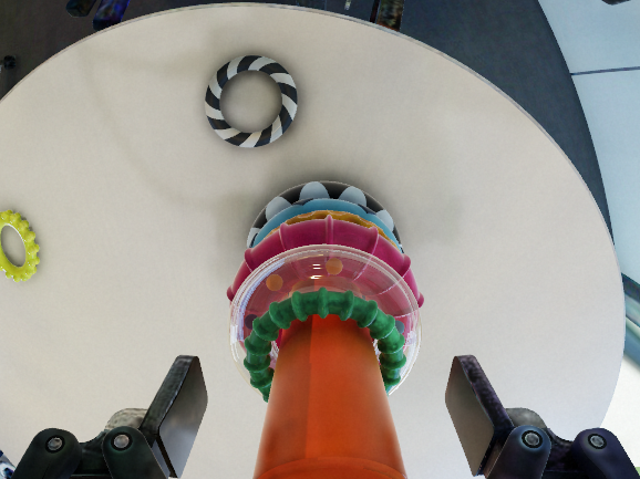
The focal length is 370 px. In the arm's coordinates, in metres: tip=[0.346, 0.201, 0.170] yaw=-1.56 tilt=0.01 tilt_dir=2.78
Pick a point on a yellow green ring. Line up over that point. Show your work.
Yellow green ring: pixel (2, 266)
Going straight down, the gripper lands at: (325, 252)
Gap right in the picture ~ -0.303 m
Gap up in the picture ~ -0.021 m
Picture right, in the arm's axes = (cos(yaw), sin(yaw)) = (cos(-1.56), sin(-1.56)) = (0.011, -1.000)
Picture up, in the arm's axes = (-sin(yaw), cos(yaw)) = (1.000, 0.011)
Move = gap right * picture right + gap up * picture up = -0.303 * (0.011, -1.000) + (-0.021) * (1.000, 0.011) = (-0.024, 0.303) m
New position = tip + move = (0.346, 0.201) + (-0.024, 0.303) = (0.322, 0.504) m
Length of the move = sqrt((-0.024)**2 + 0.303**2) = 0.304 m
Lined up to begin with (within 0.02 m)? 0.304 >= 0.02, so no
